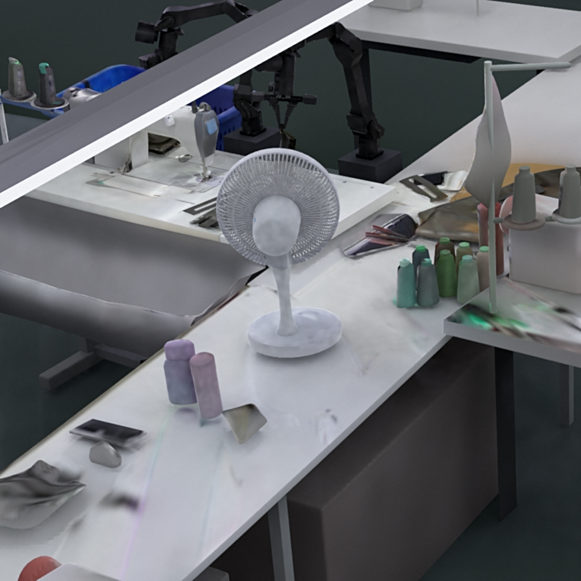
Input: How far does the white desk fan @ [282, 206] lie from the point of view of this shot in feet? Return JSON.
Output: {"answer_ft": 12.1}
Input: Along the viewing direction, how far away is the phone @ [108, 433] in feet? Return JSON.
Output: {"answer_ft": 11.9}
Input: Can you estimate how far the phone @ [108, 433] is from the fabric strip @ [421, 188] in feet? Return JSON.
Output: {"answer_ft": 4.8}
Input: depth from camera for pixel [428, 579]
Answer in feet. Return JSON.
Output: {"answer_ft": 13.6}
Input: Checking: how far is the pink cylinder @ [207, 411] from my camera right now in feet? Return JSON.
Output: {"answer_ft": 12.0}
